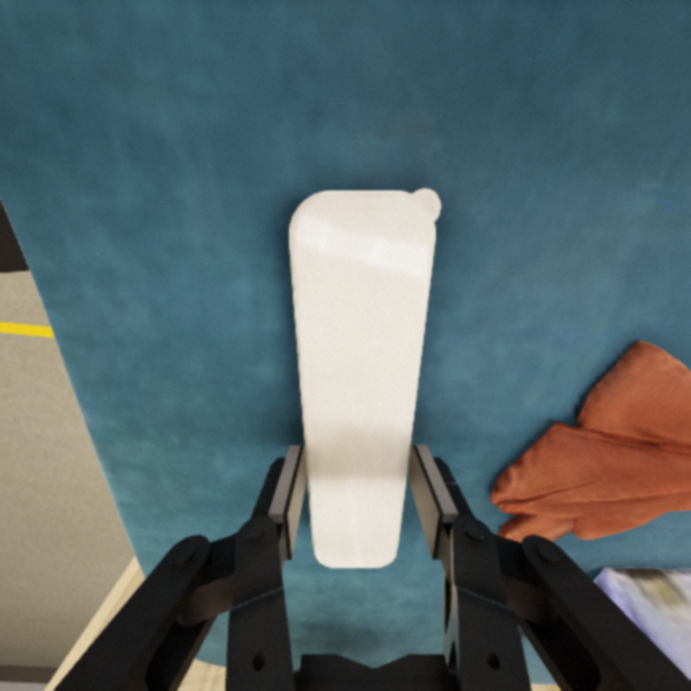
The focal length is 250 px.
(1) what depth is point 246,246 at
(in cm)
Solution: Roughly 10.5 centimetres from the viewpoint.
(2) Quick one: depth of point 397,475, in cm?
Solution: 12.3 centimetres, roughly.
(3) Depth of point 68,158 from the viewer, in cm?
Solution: That's 9.4 centimetres.
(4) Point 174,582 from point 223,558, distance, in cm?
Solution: About 1.3 centimetres, straight-line.
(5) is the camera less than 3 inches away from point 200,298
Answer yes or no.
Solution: No
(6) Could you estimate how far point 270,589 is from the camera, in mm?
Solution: 64 millimetres.
